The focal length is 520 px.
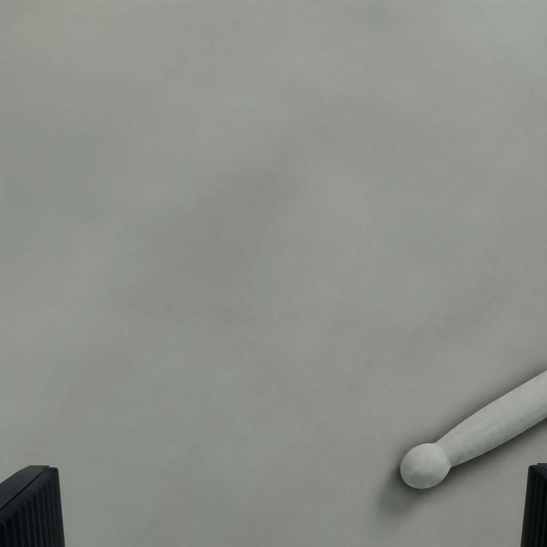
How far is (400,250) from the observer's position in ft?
0.755

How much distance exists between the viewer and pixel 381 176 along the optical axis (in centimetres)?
24.4

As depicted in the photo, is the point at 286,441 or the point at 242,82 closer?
the point at 286,441

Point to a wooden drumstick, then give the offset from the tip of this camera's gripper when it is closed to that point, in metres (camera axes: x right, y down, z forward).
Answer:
(417, 464), offset (0.048, 0.019, 0.078)

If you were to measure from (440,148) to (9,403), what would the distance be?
0.221 meters

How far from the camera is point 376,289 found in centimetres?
22.3

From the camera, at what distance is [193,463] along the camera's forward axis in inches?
7.75

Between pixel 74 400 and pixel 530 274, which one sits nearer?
pixel 74 400

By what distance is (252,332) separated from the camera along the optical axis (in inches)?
8.48

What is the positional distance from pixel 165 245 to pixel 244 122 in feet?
0.244

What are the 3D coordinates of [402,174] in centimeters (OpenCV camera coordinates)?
(6.1, -4.7, 24.4)

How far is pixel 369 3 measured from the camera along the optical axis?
0.927 ft

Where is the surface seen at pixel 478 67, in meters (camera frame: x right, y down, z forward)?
(0.106, -0.107, 0.268)

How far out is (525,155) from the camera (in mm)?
249

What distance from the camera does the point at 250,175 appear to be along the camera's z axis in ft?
0.795

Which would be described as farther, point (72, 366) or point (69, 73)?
point (69, 73)

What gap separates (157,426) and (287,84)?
17.4 cm

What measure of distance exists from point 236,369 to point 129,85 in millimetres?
154
